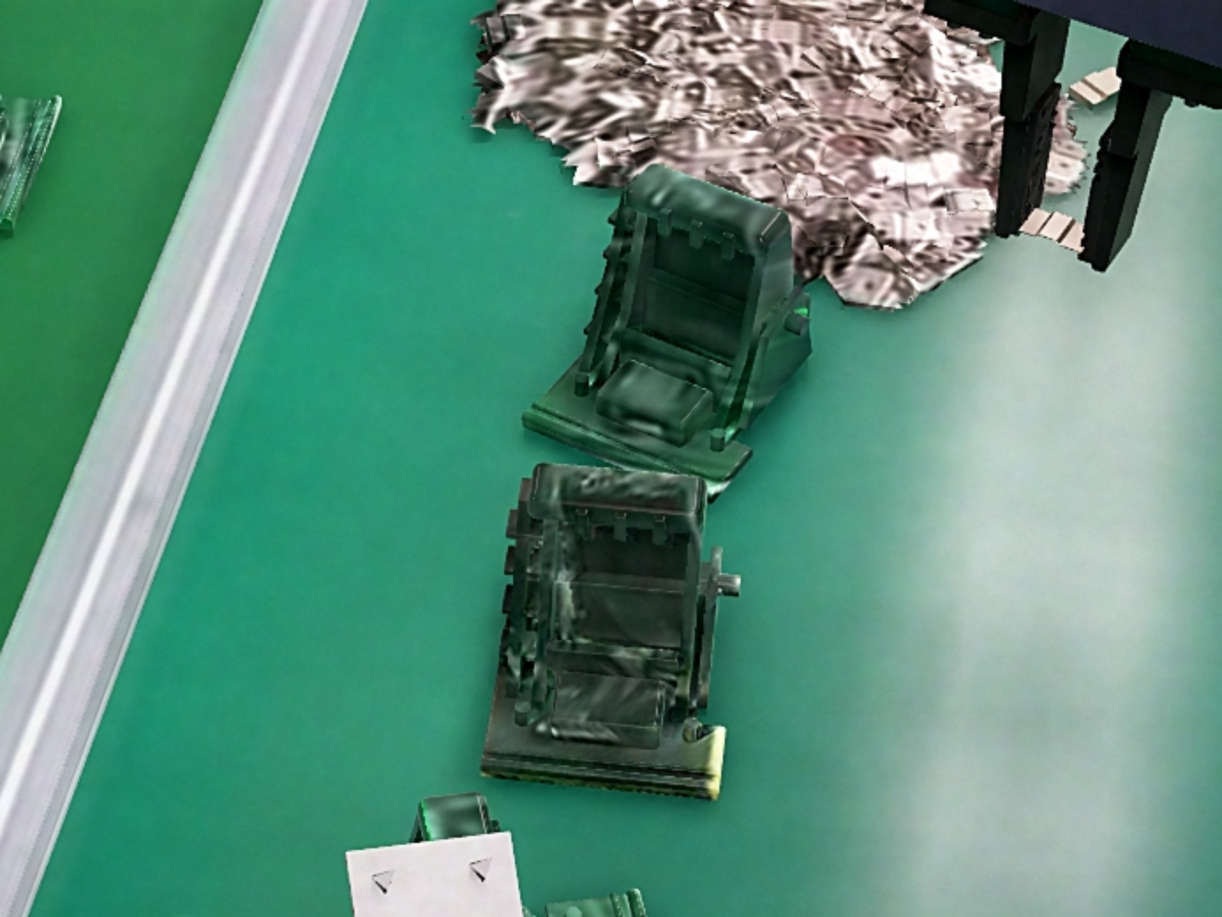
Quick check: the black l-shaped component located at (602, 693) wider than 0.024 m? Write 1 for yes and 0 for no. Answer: 1
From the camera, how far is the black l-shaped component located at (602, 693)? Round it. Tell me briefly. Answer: The depth is 0.91 m.
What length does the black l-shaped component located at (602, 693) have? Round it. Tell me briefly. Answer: Looks like 0.07 m.
